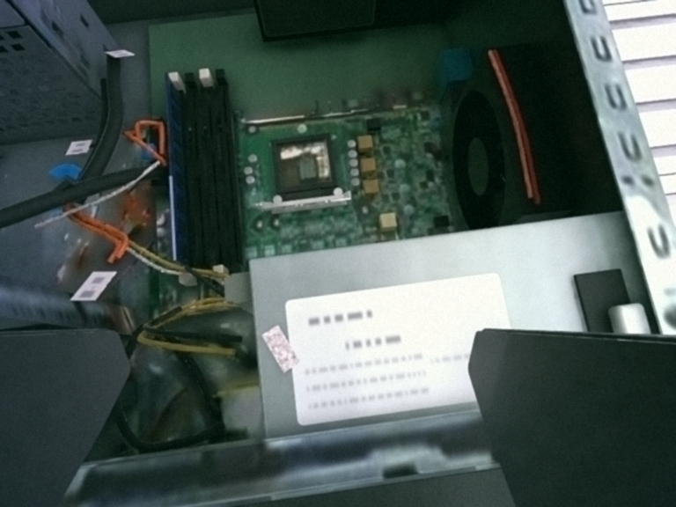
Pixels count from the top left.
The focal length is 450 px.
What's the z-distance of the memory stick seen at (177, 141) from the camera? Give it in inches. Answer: about 12.4 inches
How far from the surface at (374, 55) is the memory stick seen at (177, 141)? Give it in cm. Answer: about 16.7 centimeters
